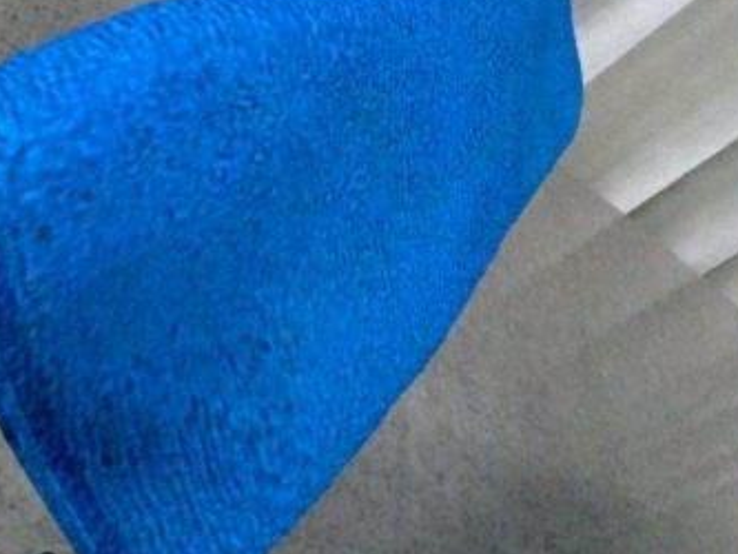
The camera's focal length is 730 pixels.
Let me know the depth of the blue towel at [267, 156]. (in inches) 5.1
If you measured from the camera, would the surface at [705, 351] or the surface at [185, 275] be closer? surface at [185, 275]
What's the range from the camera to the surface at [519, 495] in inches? 14.6
